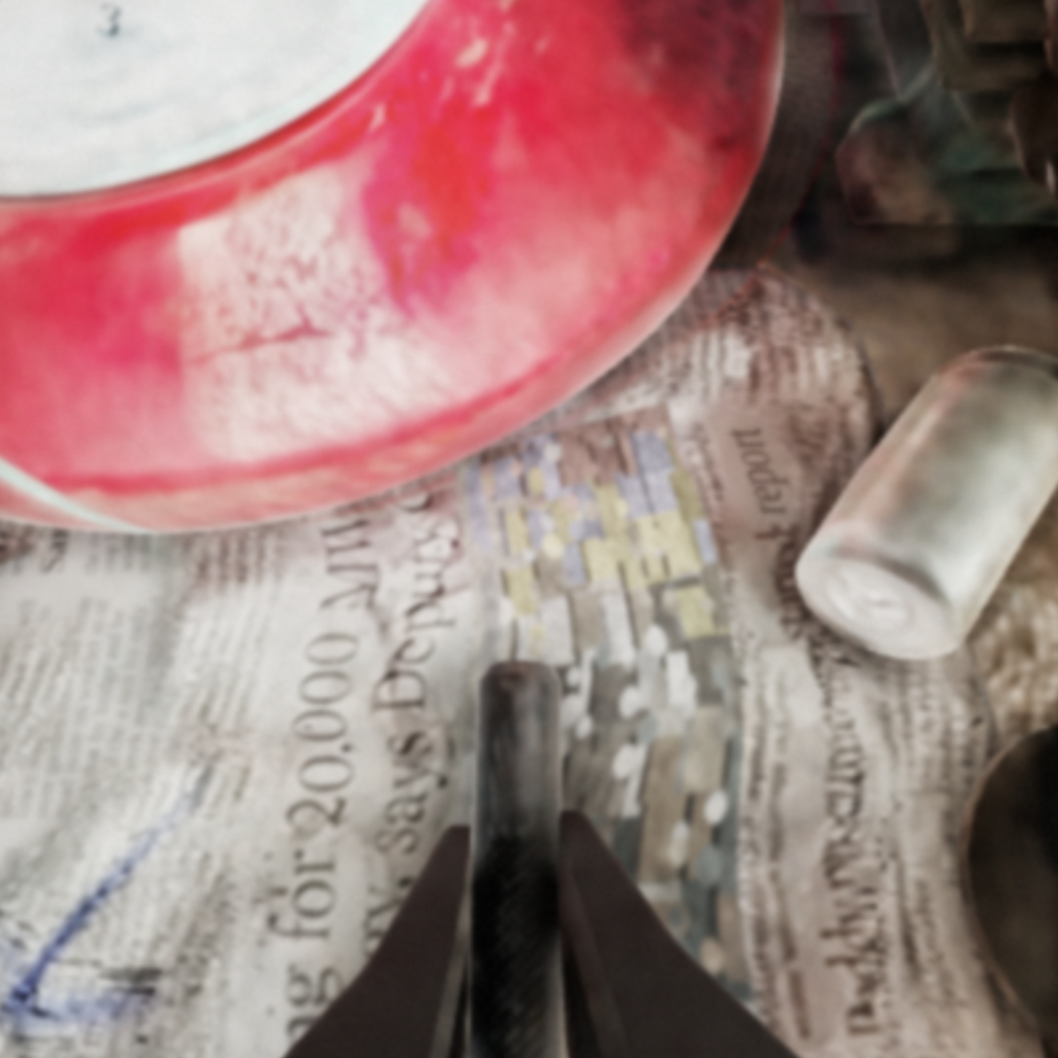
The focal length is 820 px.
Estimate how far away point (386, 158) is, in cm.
12.6
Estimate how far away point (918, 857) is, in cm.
13.0
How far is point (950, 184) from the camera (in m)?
0.166
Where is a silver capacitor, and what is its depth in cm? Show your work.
Pixel: (992, 418)
Edges: (853, 641), (1045, 354)
Apparent size = √((1045 - 853)² + (641 - 354)²) = 345 px
True size ≈ 5.6 cm
Depth = focal length · true size / apparent size = 820 · 5.6 / 345 = 13.3 cm
